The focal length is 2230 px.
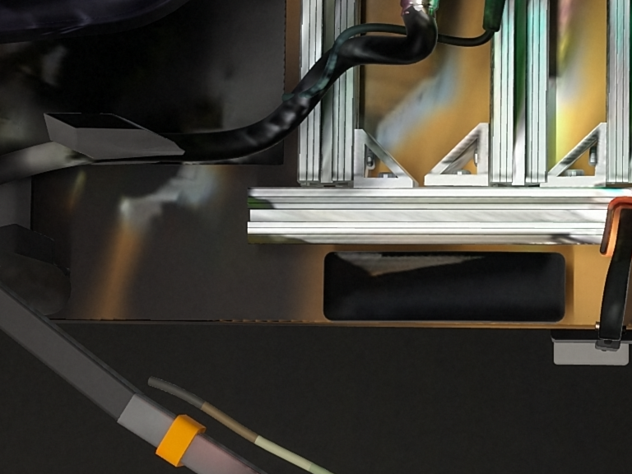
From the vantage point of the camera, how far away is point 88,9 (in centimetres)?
128.0

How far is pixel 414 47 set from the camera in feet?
4.56

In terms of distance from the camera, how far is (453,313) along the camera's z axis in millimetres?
1433

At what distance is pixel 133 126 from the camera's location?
1.32 m

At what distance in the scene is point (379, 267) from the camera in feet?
4.73
